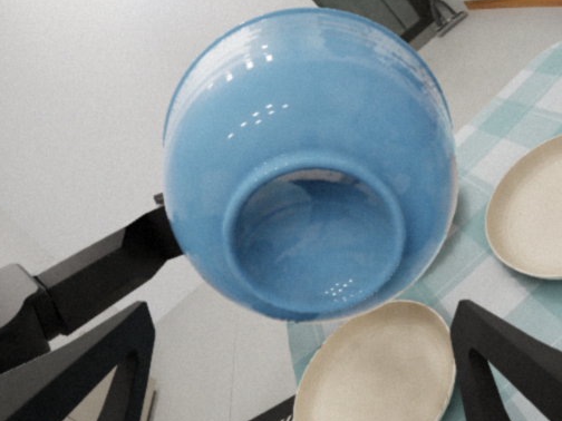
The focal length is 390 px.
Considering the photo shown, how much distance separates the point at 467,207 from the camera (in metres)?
0.470

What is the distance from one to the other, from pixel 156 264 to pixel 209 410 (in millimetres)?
1066

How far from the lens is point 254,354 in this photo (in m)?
1.437

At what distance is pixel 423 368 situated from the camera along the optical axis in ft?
1.153

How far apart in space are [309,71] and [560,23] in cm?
193.2

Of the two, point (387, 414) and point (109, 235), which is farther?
point (109, 235)

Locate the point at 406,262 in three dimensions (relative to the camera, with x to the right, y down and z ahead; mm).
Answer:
(51, 21, 153)

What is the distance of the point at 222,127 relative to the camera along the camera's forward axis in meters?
0.137

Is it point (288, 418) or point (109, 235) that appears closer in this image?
point (109, 235)

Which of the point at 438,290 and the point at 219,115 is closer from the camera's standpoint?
the point at 219,115

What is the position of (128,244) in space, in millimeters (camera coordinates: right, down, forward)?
(-211, 48, 512)

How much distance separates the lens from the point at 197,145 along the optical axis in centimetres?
14.2

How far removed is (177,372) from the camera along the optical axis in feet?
5.906

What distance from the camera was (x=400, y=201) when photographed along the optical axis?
0.139 meters

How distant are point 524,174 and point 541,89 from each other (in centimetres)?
20.5

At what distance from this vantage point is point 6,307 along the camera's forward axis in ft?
1.108
